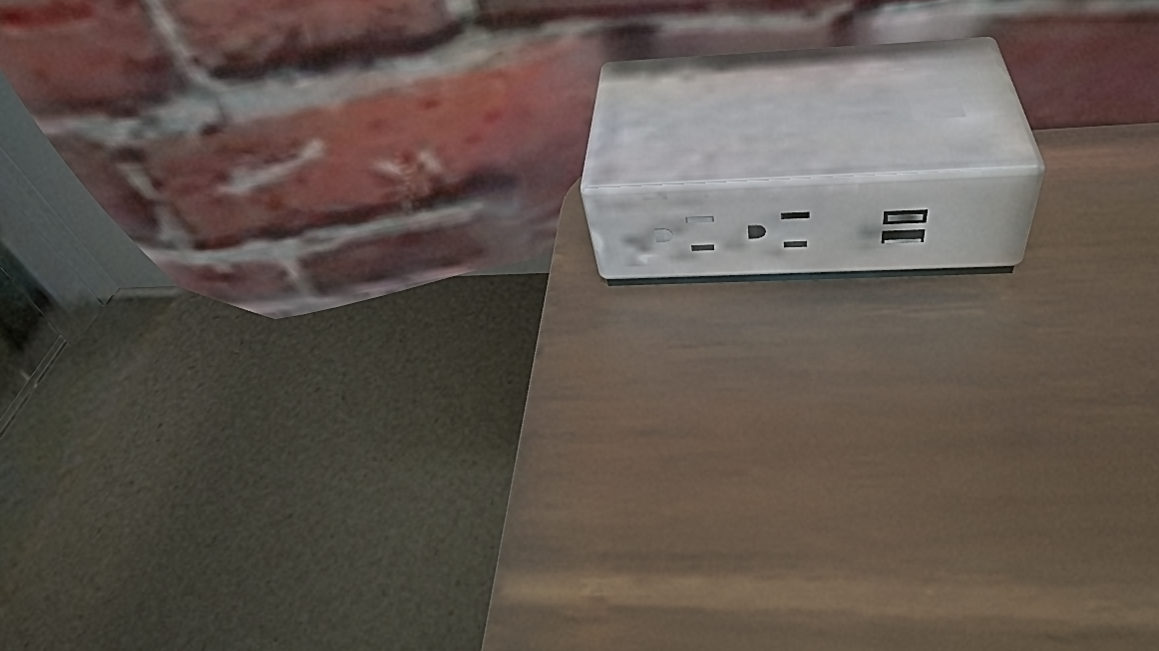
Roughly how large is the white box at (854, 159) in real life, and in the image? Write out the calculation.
Physical size ≈ 13.8 cm
Endpoints: (583, 168), (1040, 153)
Apparent size = √((1040 - 583)² + (168 - 153)²) = 457 px
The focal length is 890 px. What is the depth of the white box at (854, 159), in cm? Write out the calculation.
Depth = focal length × physical size / apparent size = 890 × 13.8 / 457 = 26.9 cm
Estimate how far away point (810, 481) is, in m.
0.251
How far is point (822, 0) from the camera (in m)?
0.312
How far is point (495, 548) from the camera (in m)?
1.171
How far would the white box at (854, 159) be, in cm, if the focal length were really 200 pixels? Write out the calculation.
Depth = focal length × physical size / apparent size = 200 × 13.8 / 457 = 6.0 cm
